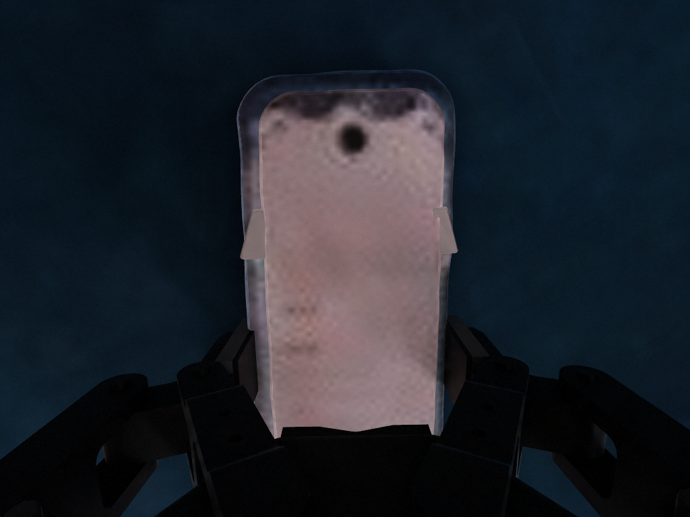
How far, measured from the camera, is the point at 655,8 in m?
0.143

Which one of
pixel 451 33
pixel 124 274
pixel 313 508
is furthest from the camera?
pixel 124 274

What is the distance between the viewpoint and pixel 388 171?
0.409ft

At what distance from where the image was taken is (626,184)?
0.157 metres

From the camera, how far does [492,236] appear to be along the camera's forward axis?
162 mm

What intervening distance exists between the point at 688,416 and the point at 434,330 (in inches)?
5.30

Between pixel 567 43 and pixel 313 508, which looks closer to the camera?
pixel 313 508

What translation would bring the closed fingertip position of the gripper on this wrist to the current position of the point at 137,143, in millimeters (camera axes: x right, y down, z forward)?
(-81, -75, 2)

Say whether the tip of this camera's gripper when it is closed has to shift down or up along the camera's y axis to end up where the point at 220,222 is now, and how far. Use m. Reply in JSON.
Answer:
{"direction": "up", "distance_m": 0.045}

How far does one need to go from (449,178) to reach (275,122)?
0.056m

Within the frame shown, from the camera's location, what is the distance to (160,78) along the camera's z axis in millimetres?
150

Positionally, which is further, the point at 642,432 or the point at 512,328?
the point at 512,328

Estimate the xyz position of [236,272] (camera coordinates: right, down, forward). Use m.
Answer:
(-0.044, 0.006, 0.165)

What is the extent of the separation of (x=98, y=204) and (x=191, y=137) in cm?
4.6

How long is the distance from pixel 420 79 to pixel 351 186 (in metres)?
0.037

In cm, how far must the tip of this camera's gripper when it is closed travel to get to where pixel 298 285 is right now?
3.5

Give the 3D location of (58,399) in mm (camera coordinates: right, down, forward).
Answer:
(-125, 62, 179)

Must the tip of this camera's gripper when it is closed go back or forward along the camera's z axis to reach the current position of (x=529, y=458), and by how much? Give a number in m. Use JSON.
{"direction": "forward", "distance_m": 0.030}

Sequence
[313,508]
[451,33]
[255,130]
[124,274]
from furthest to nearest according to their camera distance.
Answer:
[124,274], [451,33], [255,130], [313,508]

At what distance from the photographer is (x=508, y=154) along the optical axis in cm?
15.5

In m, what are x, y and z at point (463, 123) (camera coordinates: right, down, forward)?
(0.044, -0.050, 0.152)

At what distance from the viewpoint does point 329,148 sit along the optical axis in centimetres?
12.3

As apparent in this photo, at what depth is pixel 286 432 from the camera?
0.281 feet

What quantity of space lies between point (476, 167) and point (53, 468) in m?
0.150

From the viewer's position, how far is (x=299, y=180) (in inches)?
4.91

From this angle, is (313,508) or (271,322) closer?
(313,508)

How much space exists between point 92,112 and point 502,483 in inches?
6.80
